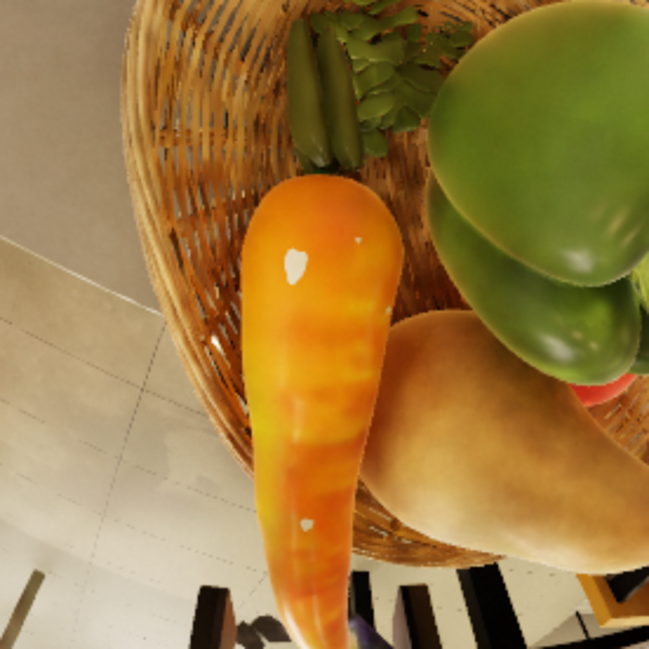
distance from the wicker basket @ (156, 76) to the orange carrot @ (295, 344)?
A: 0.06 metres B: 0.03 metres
A

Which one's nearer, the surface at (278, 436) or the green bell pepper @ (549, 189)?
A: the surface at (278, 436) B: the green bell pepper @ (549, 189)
B

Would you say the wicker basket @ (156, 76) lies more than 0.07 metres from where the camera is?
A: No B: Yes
B

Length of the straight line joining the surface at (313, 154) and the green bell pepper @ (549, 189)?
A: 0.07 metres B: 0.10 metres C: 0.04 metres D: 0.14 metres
A

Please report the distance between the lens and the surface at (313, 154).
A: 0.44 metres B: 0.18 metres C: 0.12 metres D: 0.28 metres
C

